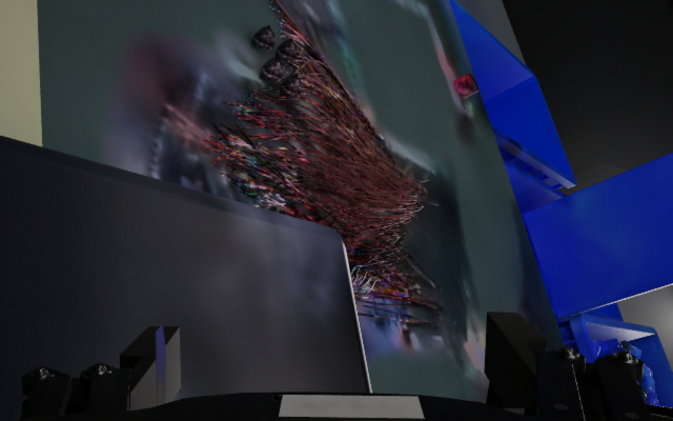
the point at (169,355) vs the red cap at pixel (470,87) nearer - The point at (169,355)
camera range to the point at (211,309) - 21 cm
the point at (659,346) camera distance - 144 cm
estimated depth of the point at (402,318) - 63 cm
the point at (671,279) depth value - 99 cm
